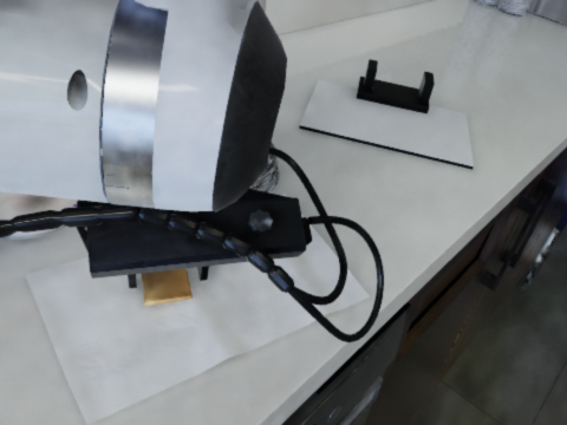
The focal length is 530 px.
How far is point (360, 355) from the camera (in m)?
0.55
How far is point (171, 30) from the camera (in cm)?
20.6
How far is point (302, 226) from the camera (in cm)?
35.2
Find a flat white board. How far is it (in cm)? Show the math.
Position in the image: (341, 110)
Opposite edges: (314, 88), (467, 125)
Apparent span = √((467 - 314)² + (125 - 88)²) = 157 px
Real span ≈ 27.0 cm
Depth = focal length × real span / apparent span = 530 × 27.0 / 157 = 91.1 cm
